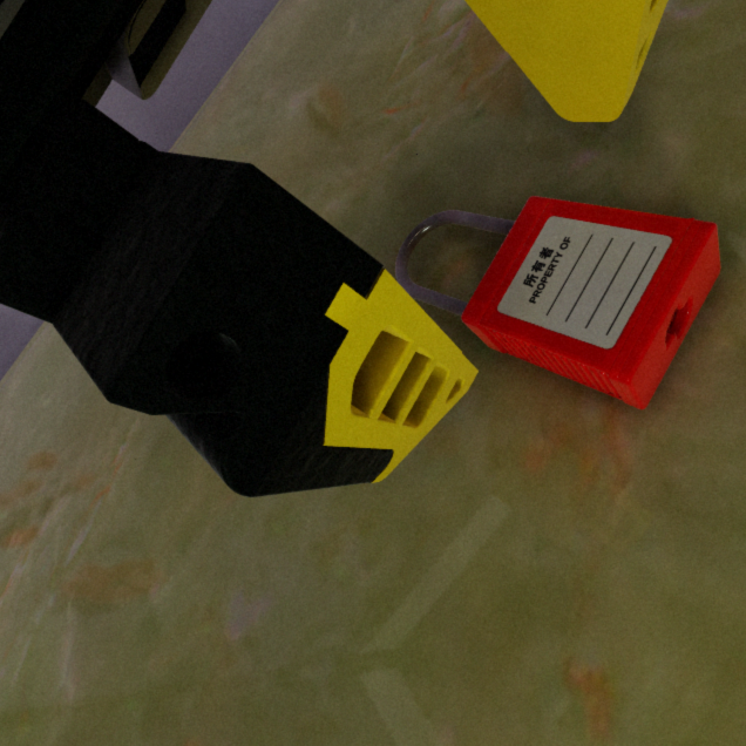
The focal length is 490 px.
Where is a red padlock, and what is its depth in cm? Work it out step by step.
Position in the image: (550, 313)
Edges: (519, 358), (583, 202)
Span in pixels = √((583 − 519)² + (358 − 202)²) = 169 px
Actual span ≈ 4.0 cm
Distance from the camera = focal length × actual span ÷ span in pixels = 490 × 4.0 ÷ 169 = 11.6 cm
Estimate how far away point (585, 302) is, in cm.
10.8
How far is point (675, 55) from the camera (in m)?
0.144
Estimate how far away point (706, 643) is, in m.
0.092
